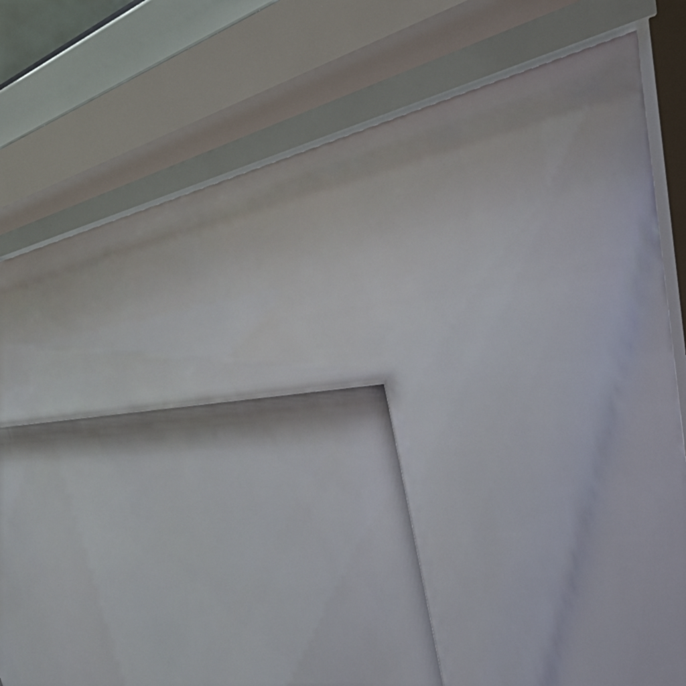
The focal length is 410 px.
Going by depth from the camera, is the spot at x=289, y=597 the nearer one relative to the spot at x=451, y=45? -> no
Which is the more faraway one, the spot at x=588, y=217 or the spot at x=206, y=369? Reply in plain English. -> The more distant is the spot at x=206, y=369.
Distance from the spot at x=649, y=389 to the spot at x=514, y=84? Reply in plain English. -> Roughly 2.8 inches in a straight line.
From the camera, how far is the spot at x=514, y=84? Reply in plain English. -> Maybe 3.4 inches.
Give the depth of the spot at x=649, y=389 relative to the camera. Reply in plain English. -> 3.5 inches or so.
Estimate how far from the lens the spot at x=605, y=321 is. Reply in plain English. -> Looks like 3.5 inches.
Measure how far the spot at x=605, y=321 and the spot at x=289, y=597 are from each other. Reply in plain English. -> Close to 5.2 inches.
